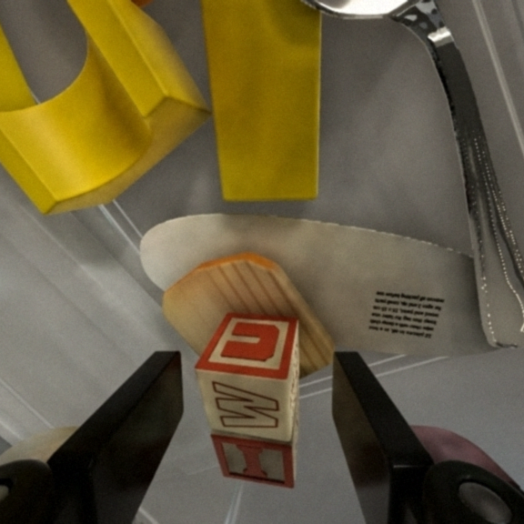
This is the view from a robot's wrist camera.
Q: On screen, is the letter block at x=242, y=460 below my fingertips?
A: Yes.
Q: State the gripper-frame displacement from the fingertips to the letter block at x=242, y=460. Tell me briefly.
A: You'd move 0.7 centimetres to the left, 4.2 centimetres down and 1.3 centimetres forward.
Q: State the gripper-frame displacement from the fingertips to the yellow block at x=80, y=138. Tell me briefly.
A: You'd move 6.0 centimetres to the left, 7.6 centimetres up and 1.4 centimetres forward.
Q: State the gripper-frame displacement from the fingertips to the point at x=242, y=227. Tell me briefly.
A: You'd move 0.7 centimetres to the left, 4.7 centimetres up and 2.5 centimetres forward.
